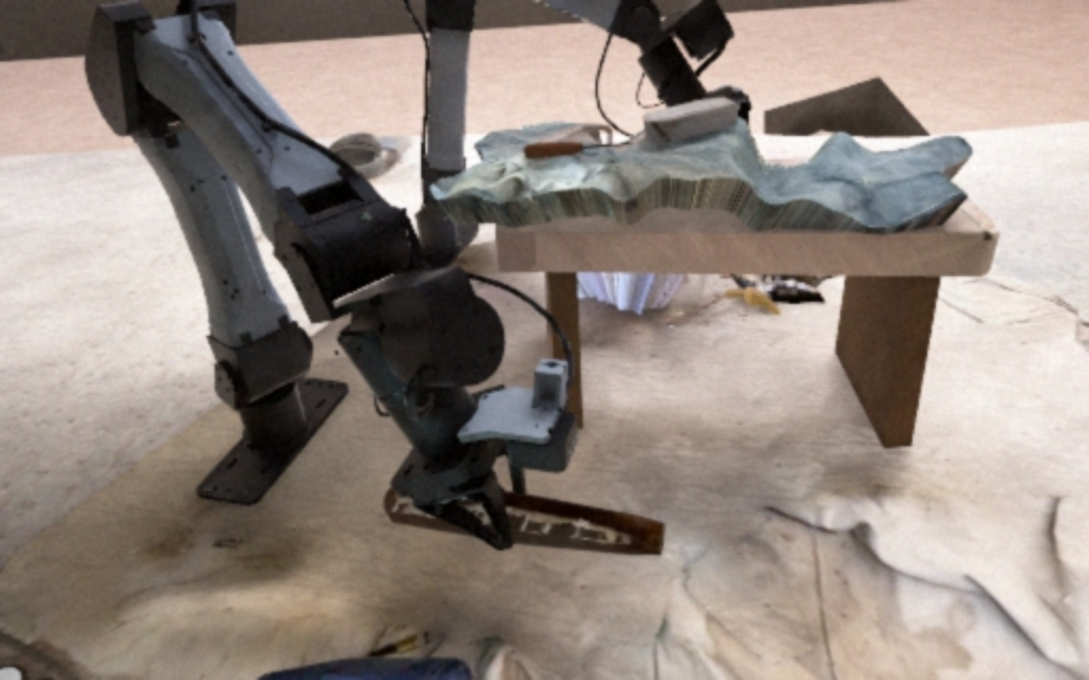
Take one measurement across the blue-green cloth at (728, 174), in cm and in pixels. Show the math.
True span ≈ 43.7 cm
Opposite edges: (463, 170), (952, 178)
Span in pixels = sqrt((952 - 463)^2 + (178 - 170)^2) = 489 px
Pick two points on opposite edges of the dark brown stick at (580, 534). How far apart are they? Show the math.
True span ≈ 3.3 cm
Opposite edges: (578, 550), (584, 505)
Span in pixels = sqrt((584 - 578)^2 + (550 - 505)^2) = 45 px
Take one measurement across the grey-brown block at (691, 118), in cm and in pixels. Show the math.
True span ≈ 9.0 cm
Opposite edges: (644, 131), (737, 107)
Span in pixels = sqrt((737 - 644)^2 + (131 - 107)^2) = 96 px
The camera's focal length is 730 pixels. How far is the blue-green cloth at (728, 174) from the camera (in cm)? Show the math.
Distance from the camera = focal length * true span / span in pixels = 730 * 43.7 / 489 = 65.2 cm
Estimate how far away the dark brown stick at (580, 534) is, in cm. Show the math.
Distance from the camera = focal length * true span / span in pixels = 730 * 3.3 / 45 = 53.5 cm
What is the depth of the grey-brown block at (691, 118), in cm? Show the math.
Distance from the camera = focal length * true span / span in pixels = 730 * 9.0 / 96 = 68.4 cm
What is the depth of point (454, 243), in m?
1.15
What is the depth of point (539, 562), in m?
0.63
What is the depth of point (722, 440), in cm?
75.2
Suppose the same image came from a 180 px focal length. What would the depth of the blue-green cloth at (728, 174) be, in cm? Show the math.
Distance from the camera = focal length * true span / span in pixels = 180 * 43.7 / 489 = 16.1 cm
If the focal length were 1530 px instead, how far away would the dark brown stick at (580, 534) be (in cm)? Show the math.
Distance from the camera = focal length * true span / span in pixels = 1530 * 3.3 / 45 = 112.2 cm
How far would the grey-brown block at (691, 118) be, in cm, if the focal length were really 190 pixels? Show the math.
Distance from the camera = focal length * true span / span in pixels = 190 * 9.0 / 96 = 17.8 cm
